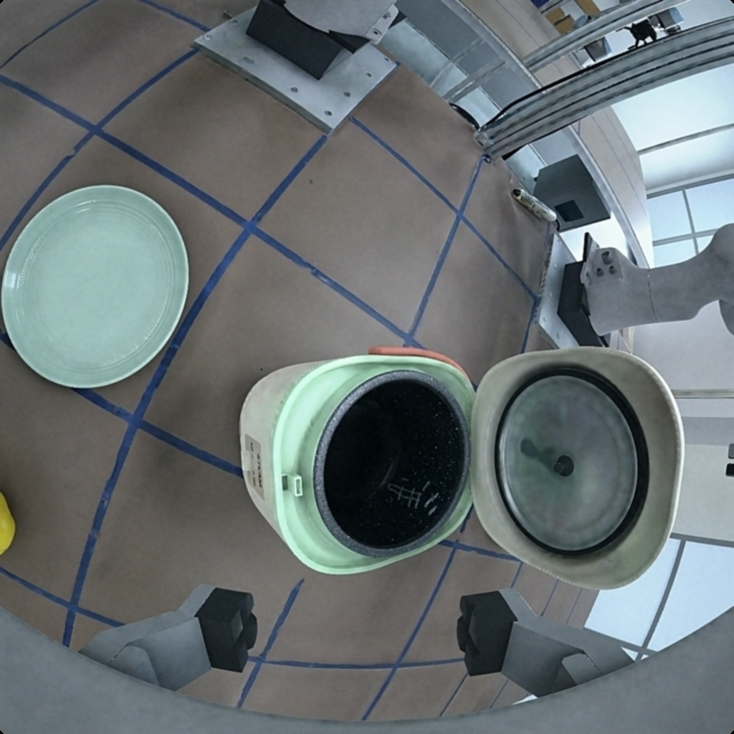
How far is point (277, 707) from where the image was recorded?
335 millimetres

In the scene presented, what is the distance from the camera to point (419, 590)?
47.0 centimetres

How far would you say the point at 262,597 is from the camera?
13.71 inches

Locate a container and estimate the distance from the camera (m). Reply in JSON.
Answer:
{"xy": [418, 451], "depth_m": 0.341}

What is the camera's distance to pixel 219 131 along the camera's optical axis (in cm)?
33.8

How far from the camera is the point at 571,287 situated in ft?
2.142

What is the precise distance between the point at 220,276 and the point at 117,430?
19.0 cm

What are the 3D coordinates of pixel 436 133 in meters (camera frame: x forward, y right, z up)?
(0.525, 0.122, 0.410)

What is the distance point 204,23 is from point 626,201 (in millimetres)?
1659

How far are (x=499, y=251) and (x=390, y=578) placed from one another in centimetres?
56.6

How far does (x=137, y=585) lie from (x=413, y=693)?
1.761 ft

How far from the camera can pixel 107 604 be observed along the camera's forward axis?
0.828ft

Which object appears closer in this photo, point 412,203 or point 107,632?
point 107,632

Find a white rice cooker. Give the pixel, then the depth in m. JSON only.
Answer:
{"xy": [586, 428], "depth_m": 0.207}

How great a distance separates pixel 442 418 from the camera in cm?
30.4

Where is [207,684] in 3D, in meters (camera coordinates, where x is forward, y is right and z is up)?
(0.294, -0.204, -0.406)

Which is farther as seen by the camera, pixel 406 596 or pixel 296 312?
pixel 406 596

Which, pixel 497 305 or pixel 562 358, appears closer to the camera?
pixel 562 358

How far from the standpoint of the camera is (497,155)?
0.597 meters

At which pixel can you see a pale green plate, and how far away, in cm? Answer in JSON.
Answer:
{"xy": [106, 290], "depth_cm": 27.5}
